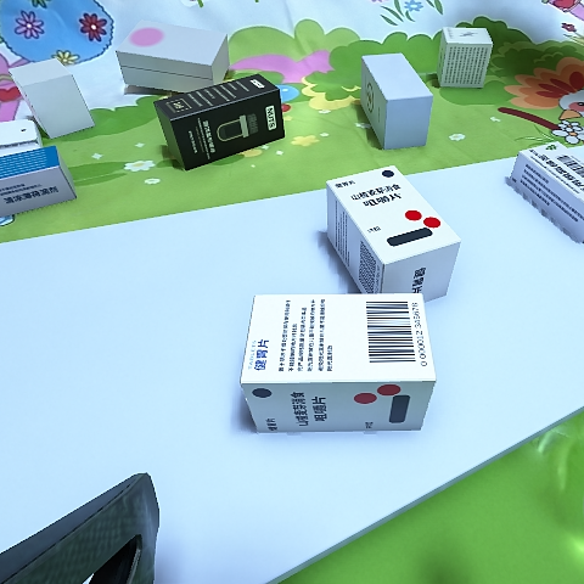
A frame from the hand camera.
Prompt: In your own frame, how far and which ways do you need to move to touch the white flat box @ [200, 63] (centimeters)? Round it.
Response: Left: 14 cm, up: 13 cm and forward: 34 cm

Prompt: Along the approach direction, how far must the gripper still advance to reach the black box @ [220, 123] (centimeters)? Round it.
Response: Roughly 26 cm

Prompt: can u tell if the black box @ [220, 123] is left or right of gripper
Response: Left

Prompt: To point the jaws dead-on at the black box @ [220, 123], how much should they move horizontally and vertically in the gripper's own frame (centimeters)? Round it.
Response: Left: 10 cm and up: 8 cm

